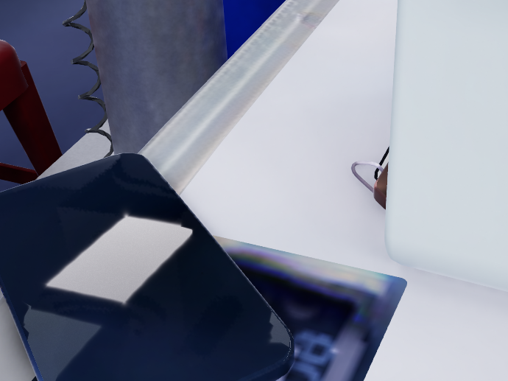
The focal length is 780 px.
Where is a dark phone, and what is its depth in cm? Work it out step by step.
Position in the image: (100, 237)
Endpoints: (19, 333), (225, 251)
Span in the image = sqrt((225 - 19)^2 + (333 - 251)^2) = 222 px
Real span: about 8.3 cm
Distance = focal length * real span / span in the image = 780 * 8.3 / 222 = 29.2 cm
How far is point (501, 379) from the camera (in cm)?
25.6
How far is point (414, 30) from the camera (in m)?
0.224
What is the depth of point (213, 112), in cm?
40.9
